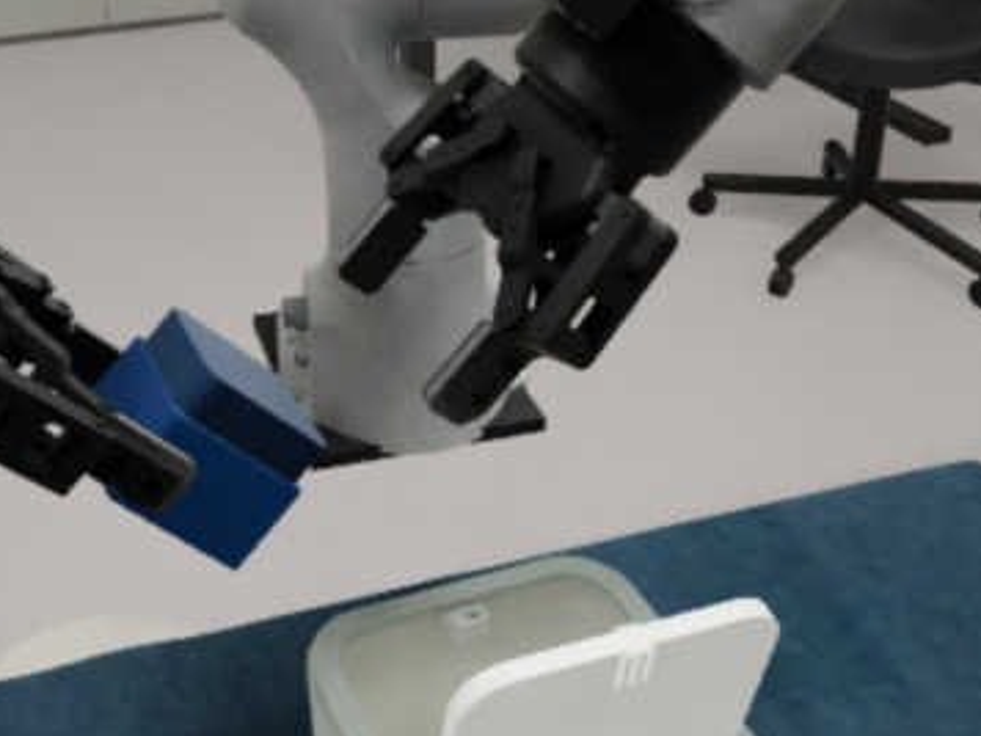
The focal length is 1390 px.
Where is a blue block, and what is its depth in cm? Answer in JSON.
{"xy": [183, 406], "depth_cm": 47.9}
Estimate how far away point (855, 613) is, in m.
0.81
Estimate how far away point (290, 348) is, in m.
1.06
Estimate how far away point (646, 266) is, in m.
0.47
